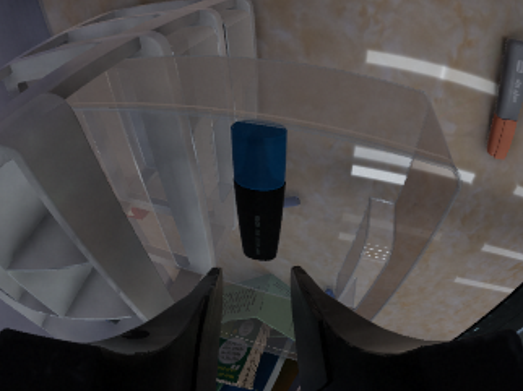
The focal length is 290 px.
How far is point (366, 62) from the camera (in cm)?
20.5
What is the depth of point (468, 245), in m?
0.317
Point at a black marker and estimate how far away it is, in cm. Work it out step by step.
Pixel: (252, 213)
Edges: (239, 220), (280, 220)
Span in the image = 280 - 239 = 41 px
Physical span ≈ 2.5 cm
Depth = focal length · physical span / span in the image = 290 · 2.5 / 41 = 17.7 cm
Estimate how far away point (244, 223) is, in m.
0.174
